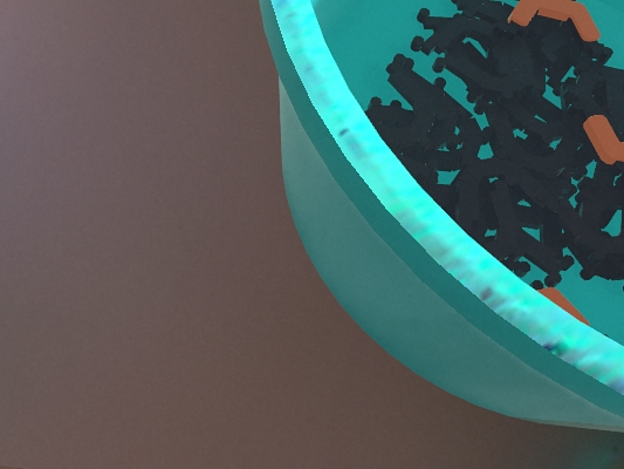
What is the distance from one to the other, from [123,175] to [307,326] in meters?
0.095

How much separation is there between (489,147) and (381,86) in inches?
2.16

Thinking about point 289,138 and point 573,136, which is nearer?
point 289,138

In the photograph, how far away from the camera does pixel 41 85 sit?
309mm

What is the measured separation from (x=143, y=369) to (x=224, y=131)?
10.7cm

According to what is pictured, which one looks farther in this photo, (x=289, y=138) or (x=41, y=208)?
(x=41, y=208)

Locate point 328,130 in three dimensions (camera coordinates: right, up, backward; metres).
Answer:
(0.004, 0.026, -0.183)

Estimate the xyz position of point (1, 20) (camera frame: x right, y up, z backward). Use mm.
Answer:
(-134, 92, -320)

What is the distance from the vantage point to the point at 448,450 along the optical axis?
0.885 ft

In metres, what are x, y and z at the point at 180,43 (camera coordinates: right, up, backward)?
(-0.059, 0.085, -0.332)

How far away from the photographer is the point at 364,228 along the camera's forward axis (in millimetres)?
209

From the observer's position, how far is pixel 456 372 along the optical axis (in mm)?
245

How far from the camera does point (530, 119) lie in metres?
0.325

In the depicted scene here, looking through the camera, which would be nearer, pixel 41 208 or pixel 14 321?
pixel 14 321

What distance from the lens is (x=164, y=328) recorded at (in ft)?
0.891

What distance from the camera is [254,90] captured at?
32.7 centimetres

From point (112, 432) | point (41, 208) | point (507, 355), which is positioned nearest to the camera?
point (507, 355)

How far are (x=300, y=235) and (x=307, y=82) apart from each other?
0.379ft

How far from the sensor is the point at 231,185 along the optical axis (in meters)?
0.304

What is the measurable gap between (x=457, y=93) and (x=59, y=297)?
0.192m

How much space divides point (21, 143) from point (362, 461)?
0.180 meters

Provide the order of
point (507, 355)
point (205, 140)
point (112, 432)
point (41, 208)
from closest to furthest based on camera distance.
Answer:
1. point (507, 355)
2. point (112, 432)
3. point (41, 208)
4. point (205, 140)

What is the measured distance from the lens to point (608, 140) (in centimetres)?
31.1
